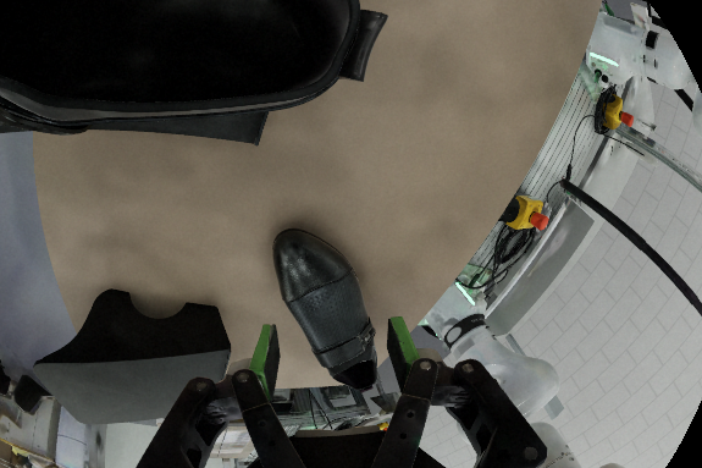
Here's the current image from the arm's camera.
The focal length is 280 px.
Which way and how far, on each of its three axes, should the hand travel to reach the point at (342, 138)?
Approximately 0.014 meters to the right, 0.110 meters up and 0.130 meters forward.
How deep is the black stand at (137, 352) relative to the fingertips, in the gripper's pointing direction?
0.053 meters in the pointing direction.
For the next grasp on the black stand at (137, 352), shift left or shift right?
I'd say left.
Is the gripper currently to the right of the black buckled shoe at (316, 302), so that it must move left? Reply YES or NO.
YES
vertical distance from gripper axis to the black stand at (137, 352) (tool frame)?
0.086 meters down.
Test item: indicate whether the point at (242, 268) is located left or right of the gripper.
Confirmed: left.
What is the depth value of the point at (242, 268)?
Its depth is about 0.305 meters.
